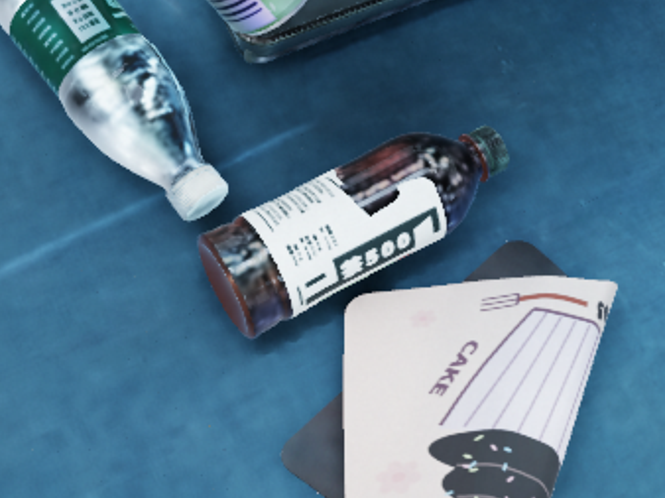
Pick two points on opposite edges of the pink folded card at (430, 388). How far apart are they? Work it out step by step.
True size ≈ 13.5 cm
Edges: (344, 361), (570, 432)
Size in pixels = sqrt((570 - 344)^2 + (432 - 361)^2) = 237 px
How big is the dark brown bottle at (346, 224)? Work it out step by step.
True size ≈ 18.0 cm
Edges: (214, 292), (483, 156)
Size in pixels = sqrt((483 - 214)^2 + (292 - 156)^2) = 301 px
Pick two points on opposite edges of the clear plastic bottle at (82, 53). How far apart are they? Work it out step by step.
True size ≈ 6.3 cm
Edges: (46, 82), (129, 17)
Size in pixels = sqrt((129 - 46)^2 + (82 - 17)^2) = 105 px
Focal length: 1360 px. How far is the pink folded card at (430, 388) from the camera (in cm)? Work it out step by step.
Distance from the camera = focal length * true size / size in pixels = 1360 * 13.5 / 237 = 77.5 cm
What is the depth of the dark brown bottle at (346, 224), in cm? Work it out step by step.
Distance from the camera = focal length * true size / size in pixels = 1360 * 18.0 / 301 = 81.3 cm
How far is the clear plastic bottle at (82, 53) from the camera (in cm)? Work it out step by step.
Distance from the camera = focal length * true size / size in pixels = 1360 * 6.3 / 105 = 81.6 cm
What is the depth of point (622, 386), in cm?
81.7
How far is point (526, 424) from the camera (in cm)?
75.5
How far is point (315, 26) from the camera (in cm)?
85.7
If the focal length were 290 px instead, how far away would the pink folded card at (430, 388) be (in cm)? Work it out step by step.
Distance from the camera = focal length * true size / size in pixels = 290 * 13.5 / 237 = 16.5 cm
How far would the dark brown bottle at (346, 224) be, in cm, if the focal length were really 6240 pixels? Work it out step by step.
Distance from the camera = focal length * true size / size in pixels = 6240 * 18.0 / 301 = 373.2 cm
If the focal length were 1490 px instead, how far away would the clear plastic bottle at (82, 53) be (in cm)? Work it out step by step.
Distance from the camera = focal length * true size / size in pixels = 1490 * 6.3 / 105 = 89.4 cm
